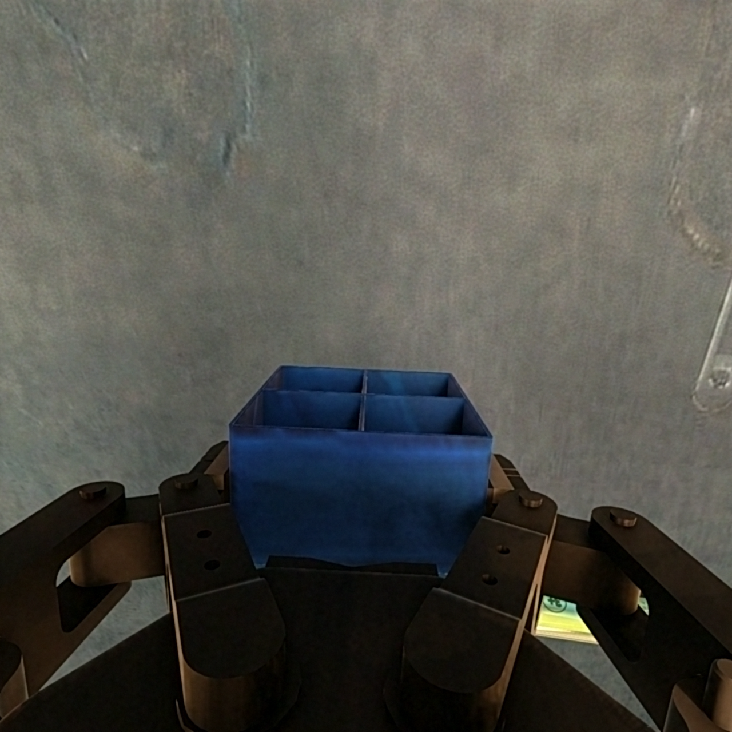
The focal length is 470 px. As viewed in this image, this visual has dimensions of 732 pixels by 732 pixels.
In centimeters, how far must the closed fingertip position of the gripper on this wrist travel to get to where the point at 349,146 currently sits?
17.0

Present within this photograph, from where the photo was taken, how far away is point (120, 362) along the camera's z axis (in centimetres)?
27.0

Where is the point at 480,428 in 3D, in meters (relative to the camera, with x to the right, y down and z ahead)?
(0.029, 0.016, 0.120)

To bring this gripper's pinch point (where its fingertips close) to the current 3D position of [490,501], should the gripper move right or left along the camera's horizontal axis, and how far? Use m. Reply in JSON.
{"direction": "right", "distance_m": 0.032}

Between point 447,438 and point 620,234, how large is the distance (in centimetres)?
20.1

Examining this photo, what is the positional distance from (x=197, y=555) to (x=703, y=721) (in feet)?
0.251

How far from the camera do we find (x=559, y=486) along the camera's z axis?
0.284 metres

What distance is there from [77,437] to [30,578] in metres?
0.234

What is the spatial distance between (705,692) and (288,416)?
0.360 feet

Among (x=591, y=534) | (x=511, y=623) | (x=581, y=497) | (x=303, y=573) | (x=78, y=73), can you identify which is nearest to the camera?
(x=511, y=623)

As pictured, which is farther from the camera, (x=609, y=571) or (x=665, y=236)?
(x=665, y=236)

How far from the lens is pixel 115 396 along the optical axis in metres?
0.275

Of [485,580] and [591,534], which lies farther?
[591,534]

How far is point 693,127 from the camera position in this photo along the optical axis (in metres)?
0.238

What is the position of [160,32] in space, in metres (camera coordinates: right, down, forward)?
(-0.101, -0.165, 0.232)

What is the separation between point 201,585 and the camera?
0.068m

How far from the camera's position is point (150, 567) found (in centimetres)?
10.4

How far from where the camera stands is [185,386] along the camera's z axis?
0.896 ft

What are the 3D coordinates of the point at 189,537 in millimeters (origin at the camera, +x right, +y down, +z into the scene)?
(-30, 29, 80)

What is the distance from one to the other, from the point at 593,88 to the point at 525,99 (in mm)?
33

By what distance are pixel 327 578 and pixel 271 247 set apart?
206mm

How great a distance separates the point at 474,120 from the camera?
9.39 inches

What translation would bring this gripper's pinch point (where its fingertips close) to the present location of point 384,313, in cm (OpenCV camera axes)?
(1.2, -6.0, 10.9)

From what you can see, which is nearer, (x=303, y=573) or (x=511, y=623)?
(x=511, y=623)

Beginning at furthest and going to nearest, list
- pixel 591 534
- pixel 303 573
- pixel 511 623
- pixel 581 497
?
pixel 581 497, pixel 591 534, pixel 303 573, pixel 511 623

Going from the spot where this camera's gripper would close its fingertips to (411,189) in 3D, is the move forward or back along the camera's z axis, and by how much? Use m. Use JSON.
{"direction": "forward", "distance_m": 0.094}

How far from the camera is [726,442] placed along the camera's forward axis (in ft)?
0.905
